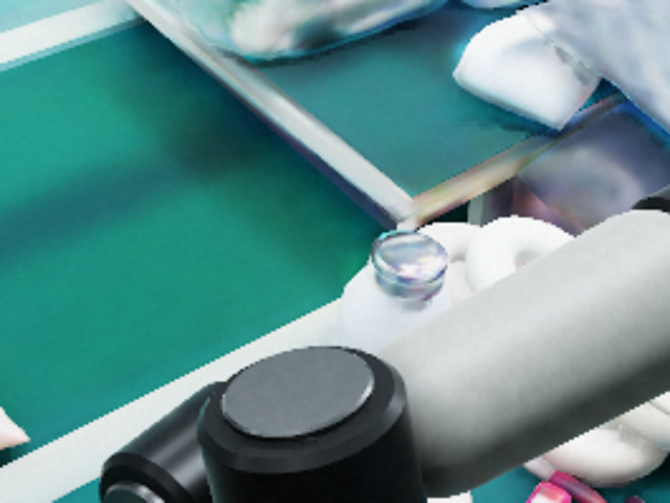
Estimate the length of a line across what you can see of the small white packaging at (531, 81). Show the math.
Physical size ≈ 8.5 cm
Endpoints: (475, 37), (573, 115)
Size in pixels = √((573 - 475)² + (115 - 37)²) = 125 px
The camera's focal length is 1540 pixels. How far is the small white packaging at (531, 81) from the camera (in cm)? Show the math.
Depth = focal length × physical size / size in pixels = 1540 × 8.5 / 125 = 104.7 cm
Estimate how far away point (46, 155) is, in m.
1.090
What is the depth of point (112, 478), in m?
0.501
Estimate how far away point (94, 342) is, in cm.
92.4
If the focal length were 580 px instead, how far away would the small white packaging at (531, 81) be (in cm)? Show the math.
Depth = focal length × physical size / size in pixels = 580 × 8.5 / 125 = 39.4 cm
